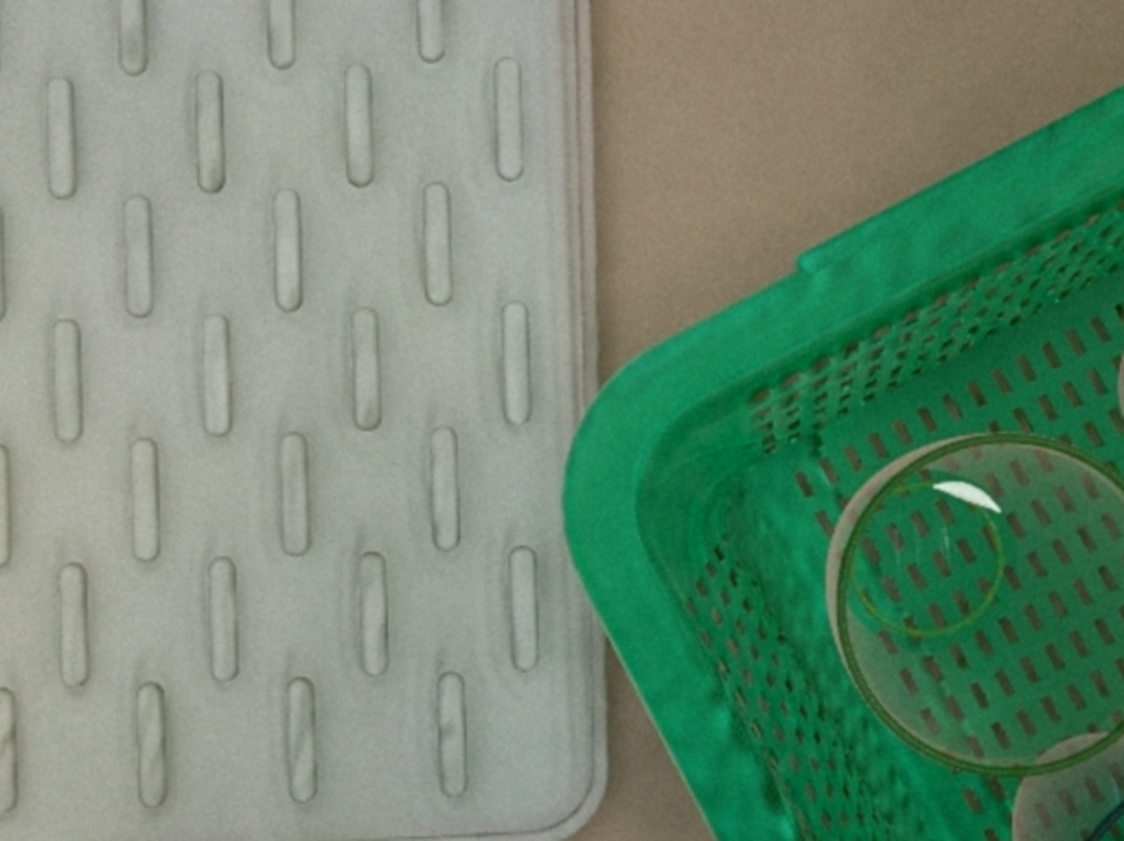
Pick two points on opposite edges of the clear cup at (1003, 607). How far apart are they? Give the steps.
Physical span ≈ 7.3 cm
Opposite edges: (1003, 433), (1003, 777)
Span in pixels = 777 - 433 = 344 px
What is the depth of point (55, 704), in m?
0.395
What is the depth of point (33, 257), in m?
0.397
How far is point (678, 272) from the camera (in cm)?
39.6
